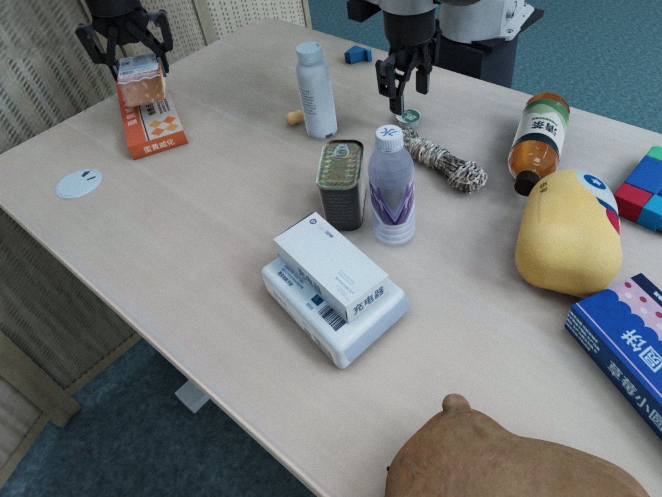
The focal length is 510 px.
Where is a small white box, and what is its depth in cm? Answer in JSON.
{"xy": [318, 247], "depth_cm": 57.0}
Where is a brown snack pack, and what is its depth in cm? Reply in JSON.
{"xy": [145, 78], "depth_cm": 82.0}
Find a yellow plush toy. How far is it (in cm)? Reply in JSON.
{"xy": [567, 213], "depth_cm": 55.6}
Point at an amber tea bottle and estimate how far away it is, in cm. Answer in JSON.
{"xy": [532, 136], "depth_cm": 69.9}
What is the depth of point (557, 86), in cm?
224.1
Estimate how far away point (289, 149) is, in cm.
83.3
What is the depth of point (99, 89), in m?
1.035
